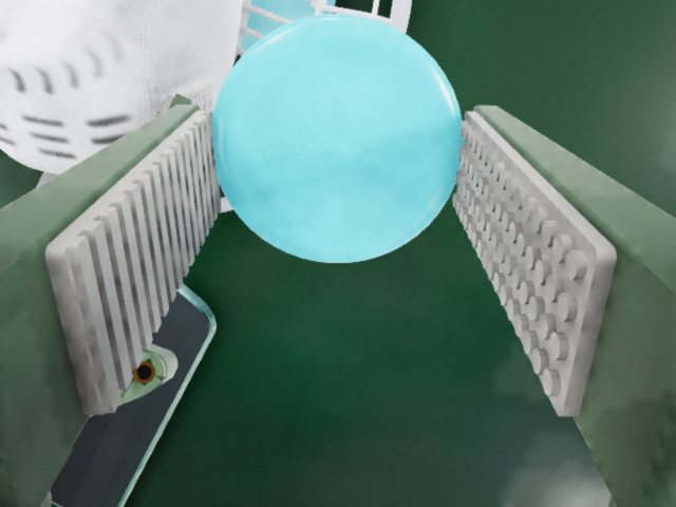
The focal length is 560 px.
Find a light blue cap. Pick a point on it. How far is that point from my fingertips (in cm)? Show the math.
Where the fingertips would meet: pixel (336, 160), depth ≈ 12.2 cm
Light blue cap: pixel (340, 163), depth ≈ 11.5 cm
Forward = object depth − fingertip depth = 11.5 − 12.2 = -0.7 cm
Right of the fingertips ≈ 0.1 cm
Down from the fingertips ≈ 0.2 cm
Distance = √(forward² + right² + down²) = √((-0.7)² + 0.1² + 0.2²) = 0.7 cm
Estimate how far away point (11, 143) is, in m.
0.184
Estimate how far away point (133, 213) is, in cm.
7.3
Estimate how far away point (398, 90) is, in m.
0.110
